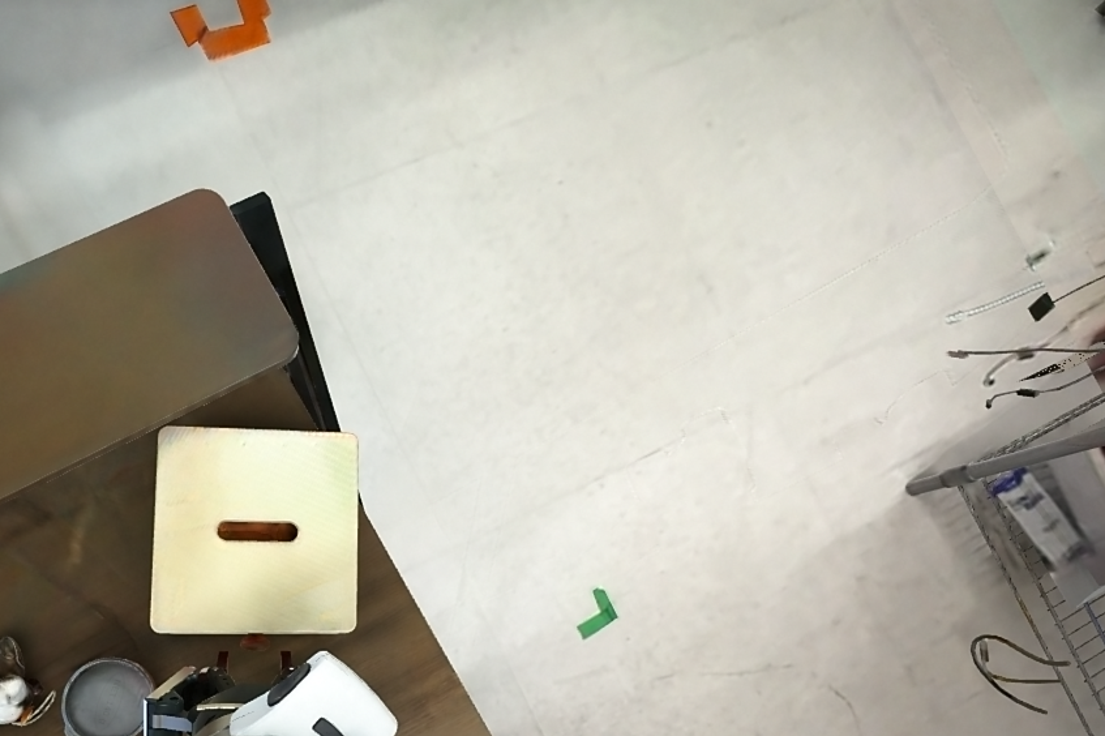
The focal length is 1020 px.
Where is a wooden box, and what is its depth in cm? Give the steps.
Position in the image: (326, 486)
Edges: (251, 650), (260, 429)
Size in pixels = √((260 - 251)² + (650 - 429)²) = 221 px
Real size ≈ 16.9 cm
Depth = focal length · real size / size in pixels = 1020 · 16.9 / 221 = 78.0 cm
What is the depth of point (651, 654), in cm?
165.6
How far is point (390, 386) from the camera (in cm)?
164.0
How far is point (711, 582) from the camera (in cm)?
169.5
